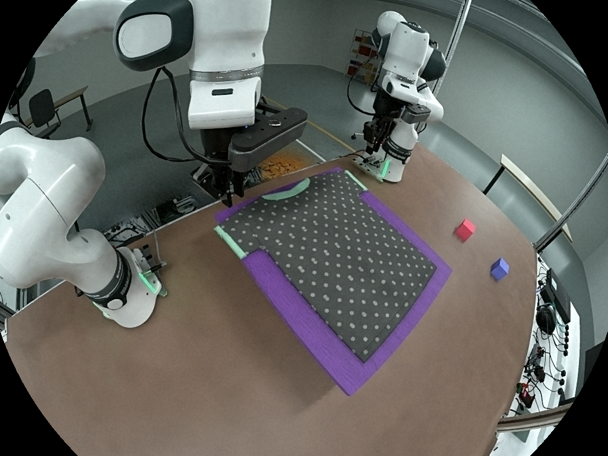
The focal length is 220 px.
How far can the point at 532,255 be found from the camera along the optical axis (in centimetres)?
81.7

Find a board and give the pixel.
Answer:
[295, 313]

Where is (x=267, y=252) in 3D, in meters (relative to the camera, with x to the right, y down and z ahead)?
(-0.078, 0.051, 0.465)

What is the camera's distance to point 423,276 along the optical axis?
0.486 metres

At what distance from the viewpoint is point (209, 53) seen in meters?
0.154

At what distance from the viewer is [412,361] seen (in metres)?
0.440

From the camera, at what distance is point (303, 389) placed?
0.380m

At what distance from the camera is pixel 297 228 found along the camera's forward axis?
51.9 cm

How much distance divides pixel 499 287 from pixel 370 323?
0.712 m

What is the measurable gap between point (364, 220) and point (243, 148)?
1.453 ft

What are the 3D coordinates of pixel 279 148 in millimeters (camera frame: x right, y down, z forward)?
(-28, -92, 244)

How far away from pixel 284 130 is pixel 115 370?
0.602 meters

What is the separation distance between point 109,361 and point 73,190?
1.355 feet

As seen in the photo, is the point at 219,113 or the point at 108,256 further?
the point at 108,256

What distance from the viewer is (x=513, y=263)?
2.413 ft

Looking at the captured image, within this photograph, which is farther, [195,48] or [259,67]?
[259,67]

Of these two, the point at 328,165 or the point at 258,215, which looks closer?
the point at 258,215

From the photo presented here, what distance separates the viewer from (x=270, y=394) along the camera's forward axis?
36.3 centimetres
